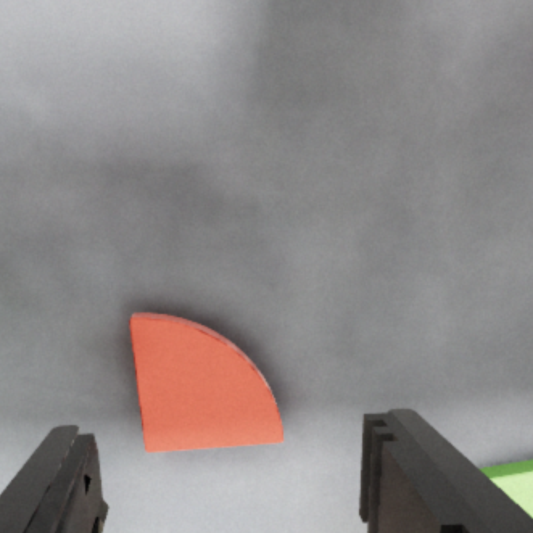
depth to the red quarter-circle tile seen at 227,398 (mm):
92
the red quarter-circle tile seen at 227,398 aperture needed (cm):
2
